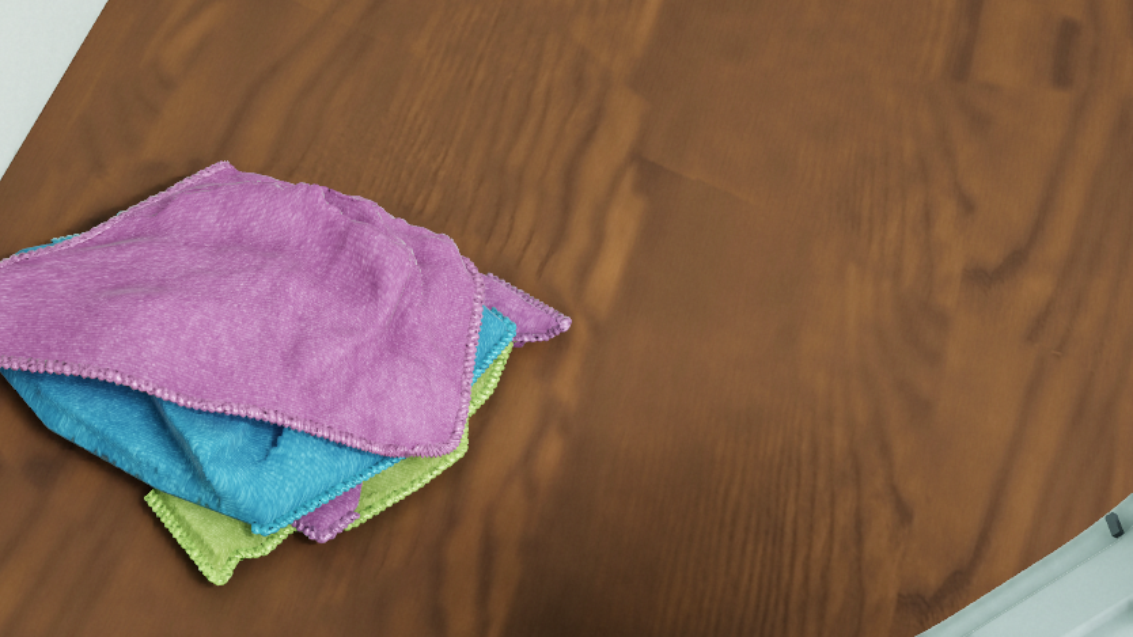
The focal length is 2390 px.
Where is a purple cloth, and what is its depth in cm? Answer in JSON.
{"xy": [262, 342], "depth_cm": 119.1}
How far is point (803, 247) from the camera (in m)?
1.34
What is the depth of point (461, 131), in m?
1.40
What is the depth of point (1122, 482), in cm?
123.8
